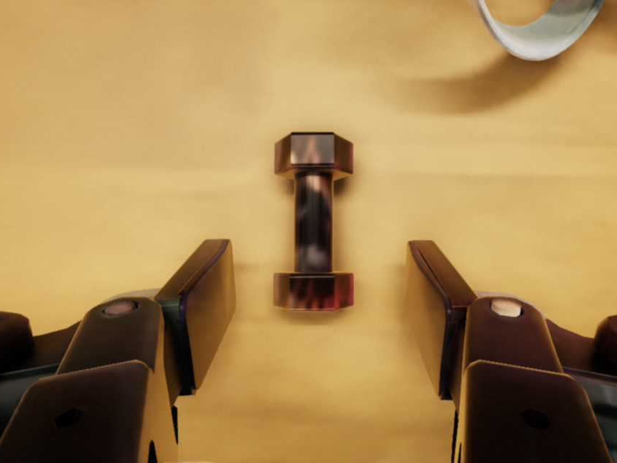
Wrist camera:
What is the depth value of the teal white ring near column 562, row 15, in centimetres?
About 11.9 cm.
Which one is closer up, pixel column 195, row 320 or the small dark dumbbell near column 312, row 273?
Pixel column 195, row 320.
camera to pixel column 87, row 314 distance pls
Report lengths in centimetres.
About 6.6 cm.
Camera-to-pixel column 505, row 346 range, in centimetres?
About 5.4 cm.
